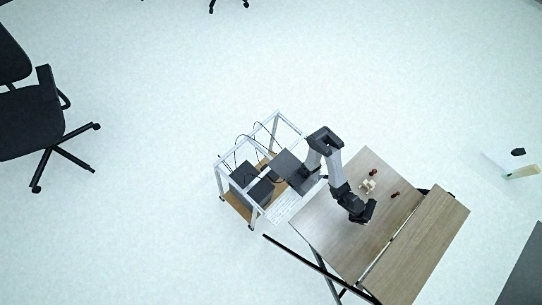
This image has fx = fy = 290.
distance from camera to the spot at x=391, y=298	1.20 m
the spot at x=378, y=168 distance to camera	1.59 m
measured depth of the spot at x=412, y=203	1.53 m
